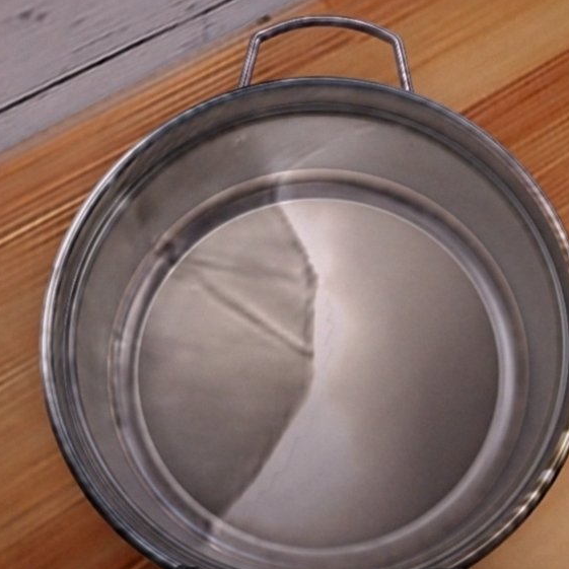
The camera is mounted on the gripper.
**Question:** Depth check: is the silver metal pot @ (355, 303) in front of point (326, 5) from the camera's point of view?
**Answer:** Yep.

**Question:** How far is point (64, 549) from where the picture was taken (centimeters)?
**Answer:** Depth: 15.2 centimeters.

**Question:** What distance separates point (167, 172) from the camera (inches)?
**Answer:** Approximately 6.0 inches.

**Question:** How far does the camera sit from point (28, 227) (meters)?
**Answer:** About 0.177 meters.

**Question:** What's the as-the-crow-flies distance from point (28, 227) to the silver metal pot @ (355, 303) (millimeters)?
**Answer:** Somewhere around 79 millimeters.

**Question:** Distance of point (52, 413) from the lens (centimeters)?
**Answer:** 12.5 centimeters.

